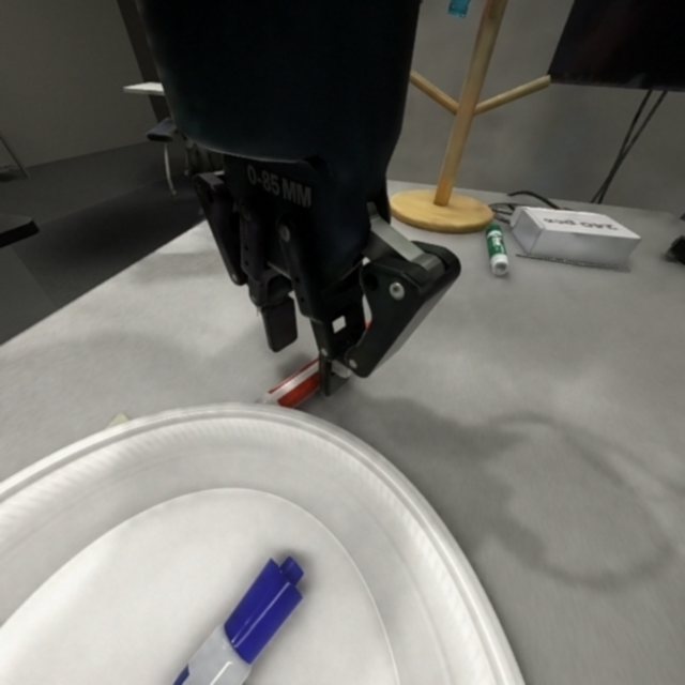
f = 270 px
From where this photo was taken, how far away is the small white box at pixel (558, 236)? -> Approx. 33.0 centimetres.
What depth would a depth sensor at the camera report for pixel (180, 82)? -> Approx. 6.6 centimetres.
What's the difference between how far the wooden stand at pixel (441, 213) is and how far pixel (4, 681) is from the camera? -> Approx. 31.7 centimetres.
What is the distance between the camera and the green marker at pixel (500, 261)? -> Approx. 30.1 centimetres.
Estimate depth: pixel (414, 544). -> Approx. 10.8 centimetres.
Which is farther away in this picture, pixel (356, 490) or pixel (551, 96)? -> Pixel (551, 96).
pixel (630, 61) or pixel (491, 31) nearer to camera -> Pixel (491, 31).
